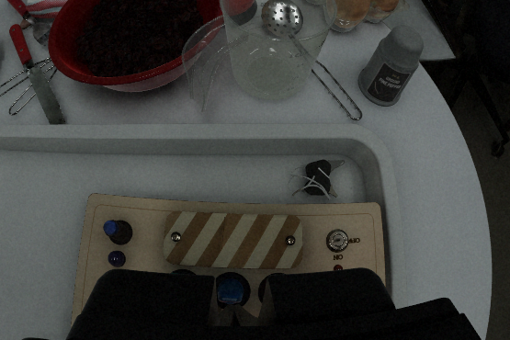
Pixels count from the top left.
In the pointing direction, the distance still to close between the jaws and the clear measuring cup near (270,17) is 17 centimetres.
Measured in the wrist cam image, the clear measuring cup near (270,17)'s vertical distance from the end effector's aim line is 15 centimetres up.
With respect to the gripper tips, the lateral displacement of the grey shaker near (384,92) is 13 centimetres to the right.
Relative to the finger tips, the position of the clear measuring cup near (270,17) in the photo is higher.
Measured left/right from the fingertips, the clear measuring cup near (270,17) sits 3 centimetres to the right.
